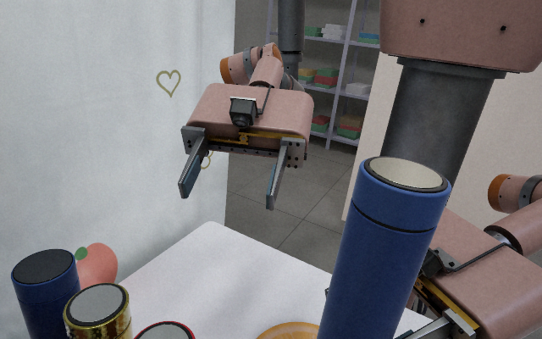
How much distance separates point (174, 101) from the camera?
0.69 meters

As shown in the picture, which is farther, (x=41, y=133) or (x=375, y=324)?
(x=41, y=133)

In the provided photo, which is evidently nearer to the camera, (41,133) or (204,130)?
(204,130)

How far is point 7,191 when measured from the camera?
45.5 centimetres

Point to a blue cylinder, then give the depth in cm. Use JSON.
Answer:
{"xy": [413, 199], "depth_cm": 20.5}

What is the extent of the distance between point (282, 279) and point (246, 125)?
47.9cm

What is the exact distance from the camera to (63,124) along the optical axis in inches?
19.77

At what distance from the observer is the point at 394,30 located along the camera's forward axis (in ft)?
1.76

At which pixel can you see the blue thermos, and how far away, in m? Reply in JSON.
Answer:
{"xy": [384, 286], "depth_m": 0.236}

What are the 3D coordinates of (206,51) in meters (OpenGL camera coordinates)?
(-0.153, 0.278, -0.754)

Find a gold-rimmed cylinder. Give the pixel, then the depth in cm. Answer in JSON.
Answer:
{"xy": [98, 302], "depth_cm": 34.9}

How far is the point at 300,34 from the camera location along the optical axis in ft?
2.50

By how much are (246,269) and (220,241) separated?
0.383 feet

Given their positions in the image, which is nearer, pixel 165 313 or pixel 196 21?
pixel 165 313

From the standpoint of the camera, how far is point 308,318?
24.55 inches

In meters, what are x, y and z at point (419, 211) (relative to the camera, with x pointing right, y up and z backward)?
(0.097, -0.027, -0.209)

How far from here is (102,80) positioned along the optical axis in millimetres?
542

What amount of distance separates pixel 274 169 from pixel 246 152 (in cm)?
6.5

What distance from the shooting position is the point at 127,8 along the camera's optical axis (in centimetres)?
54.6

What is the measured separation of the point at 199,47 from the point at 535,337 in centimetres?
198.8
